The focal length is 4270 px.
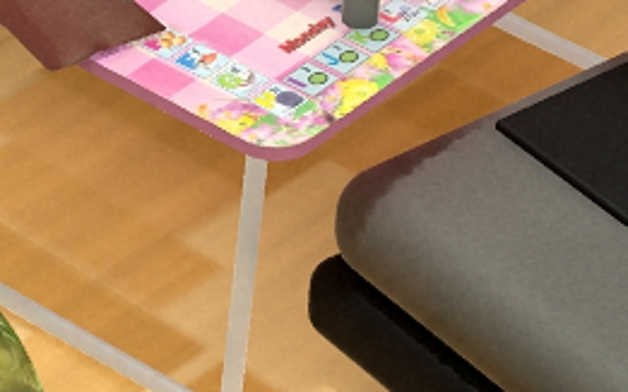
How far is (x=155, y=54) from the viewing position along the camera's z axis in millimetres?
3021

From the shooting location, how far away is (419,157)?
3.133 metres

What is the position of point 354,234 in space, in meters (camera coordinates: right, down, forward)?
(0.030, 0.028, 3.109)

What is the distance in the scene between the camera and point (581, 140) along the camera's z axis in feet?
10.318

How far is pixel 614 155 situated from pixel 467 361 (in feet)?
0.631

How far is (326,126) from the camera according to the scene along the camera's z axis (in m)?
2.962

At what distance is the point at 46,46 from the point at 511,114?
0.370 m

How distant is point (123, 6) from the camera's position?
3062 millimetres

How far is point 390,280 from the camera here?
3.091m

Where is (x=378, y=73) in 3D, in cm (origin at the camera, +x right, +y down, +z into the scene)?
(4.6, -8.7, 301.5)

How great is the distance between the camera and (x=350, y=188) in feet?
10.239

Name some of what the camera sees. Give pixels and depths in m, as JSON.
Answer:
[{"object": "reddish-brown sheet", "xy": [83, 15], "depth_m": 3.048}]

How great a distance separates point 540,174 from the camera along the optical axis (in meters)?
3.122
